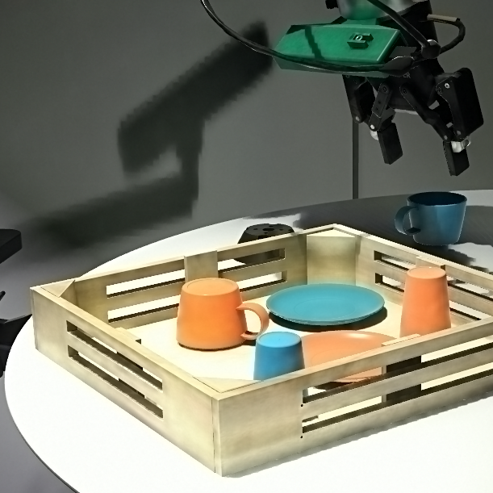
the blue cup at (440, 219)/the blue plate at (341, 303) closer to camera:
the blue plate
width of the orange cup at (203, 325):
7.1 centimetres
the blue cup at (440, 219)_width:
6.6 centimetres
